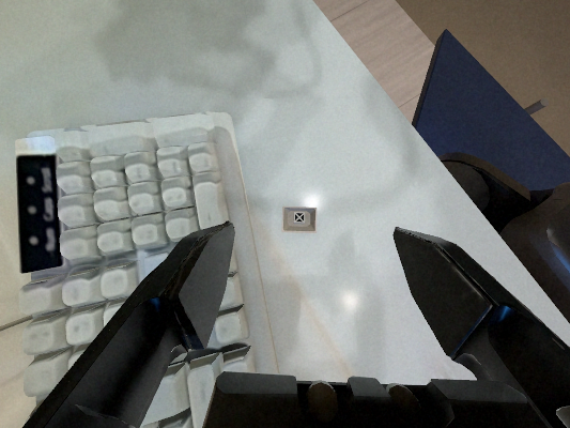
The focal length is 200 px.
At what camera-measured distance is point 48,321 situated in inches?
4.39

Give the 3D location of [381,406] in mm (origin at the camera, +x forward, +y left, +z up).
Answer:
(20, -10, -20)

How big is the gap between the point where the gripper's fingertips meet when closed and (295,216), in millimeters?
34

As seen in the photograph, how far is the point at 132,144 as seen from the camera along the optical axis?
0.420ft

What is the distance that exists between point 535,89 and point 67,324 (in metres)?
1.868

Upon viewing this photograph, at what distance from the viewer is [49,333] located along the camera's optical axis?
0.362 feet

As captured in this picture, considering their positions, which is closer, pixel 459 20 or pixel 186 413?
pixel 186 413

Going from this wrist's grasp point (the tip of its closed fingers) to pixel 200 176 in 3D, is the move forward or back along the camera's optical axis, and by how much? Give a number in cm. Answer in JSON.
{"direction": "forward", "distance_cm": 2.3}

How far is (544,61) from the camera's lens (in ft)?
3.430

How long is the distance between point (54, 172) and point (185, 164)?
0.078 metres

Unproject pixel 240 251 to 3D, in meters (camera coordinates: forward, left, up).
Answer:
(0.132, 0.029, -0.025)

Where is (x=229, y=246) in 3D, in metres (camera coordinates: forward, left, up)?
(0.095, 0.026, -0.015)

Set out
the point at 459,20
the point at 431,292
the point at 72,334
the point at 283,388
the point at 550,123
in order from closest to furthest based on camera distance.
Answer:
the point at 283,388 → the point at 431,292 → the point at 72,334 → the point at 550,123 → the point at 459,20

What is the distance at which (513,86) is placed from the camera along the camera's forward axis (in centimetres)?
102.6

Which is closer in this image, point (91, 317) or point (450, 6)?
point (91, 317)

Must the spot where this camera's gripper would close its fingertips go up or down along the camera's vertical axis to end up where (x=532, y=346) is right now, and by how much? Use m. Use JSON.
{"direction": "down", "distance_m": 0.023}

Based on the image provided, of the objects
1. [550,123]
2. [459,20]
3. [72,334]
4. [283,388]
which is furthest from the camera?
[459,20]

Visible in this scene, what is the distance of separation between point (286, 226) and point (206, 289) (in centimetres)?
7.6

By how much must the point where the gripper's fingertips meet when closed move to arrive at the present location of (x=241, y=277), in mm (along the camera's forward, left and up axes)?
(26, 42, -33)

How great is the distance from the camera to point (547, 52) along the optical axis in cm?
105.3

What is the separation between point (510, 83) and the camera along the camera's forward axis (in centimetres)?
102.8

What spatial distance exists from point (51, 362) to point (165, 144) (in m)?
0.132

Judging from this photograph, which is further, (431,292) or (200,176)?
(200,176)

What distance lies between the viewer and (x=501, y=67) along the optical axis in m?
1.043

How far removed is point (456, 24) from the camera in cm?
108.7

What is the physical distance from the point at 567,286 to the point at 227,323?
0.293 m

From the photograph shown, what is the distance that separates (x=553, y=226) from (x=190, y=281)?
289mm
